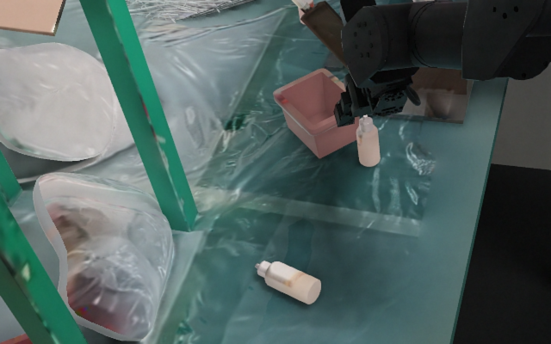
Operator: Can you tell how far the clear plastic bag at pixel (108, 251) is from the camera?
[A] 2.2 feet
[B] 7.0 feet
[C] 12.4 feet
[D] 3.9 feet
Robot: [D]
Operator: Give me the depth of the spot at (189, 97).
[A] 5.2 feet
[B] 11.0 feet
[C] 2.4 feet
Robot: [A]
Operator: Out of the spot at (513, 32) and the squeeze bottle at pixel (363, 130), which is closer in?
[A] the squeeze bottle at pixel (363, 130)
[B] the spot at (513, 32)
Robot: [B]
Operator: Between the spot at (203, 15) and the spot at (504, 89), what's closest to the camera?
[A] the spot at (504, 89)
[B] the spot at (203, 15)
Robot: [A]
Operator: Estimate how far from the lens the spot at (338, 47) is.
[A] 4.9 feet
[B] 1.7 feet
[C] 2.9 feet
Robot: [A]
